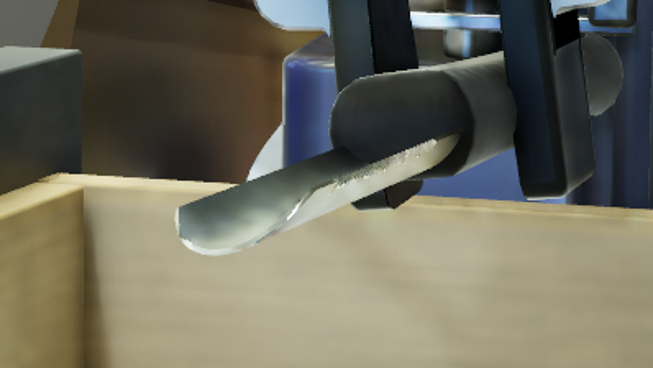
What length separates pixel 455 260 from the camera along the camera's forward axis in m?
0.67

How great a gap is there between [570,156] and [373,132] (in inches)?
1.48

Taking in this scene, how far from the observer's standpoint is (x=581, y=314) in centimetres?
66.2

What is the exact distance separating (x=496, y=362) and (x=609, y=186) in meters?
0.08

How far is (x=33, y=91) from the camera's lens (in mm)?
692

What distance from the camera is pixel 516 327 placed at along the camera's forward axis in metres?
0.67

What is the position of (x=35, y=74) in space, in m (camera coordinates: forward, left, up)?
(0.692, 0.063, 0.024)

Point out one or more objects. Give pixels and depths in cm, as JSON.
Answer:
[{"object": "black handled utensil", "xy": [415, 119], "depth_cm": 44.4}]

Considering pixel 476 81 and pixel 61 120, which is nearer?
pixel 476 81

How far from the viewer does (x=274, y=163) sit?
2.848 ft

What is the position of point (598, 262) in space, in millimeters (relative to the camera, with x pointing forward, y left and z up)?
(660, -56, -16)

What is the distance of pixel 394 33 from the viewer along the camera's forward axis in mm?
480

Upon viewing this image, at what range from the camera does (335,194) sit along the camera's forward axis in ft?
1.27

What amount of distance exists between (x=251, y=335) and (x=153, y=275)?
0.03 metres

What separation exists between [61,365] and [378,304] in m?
0.07

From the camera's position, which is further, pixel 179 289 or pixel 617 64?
pixel 179 289

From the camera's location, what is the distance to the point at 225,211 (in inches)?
15.46

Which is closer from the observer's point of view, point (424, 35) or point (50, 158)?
point (50, 158)
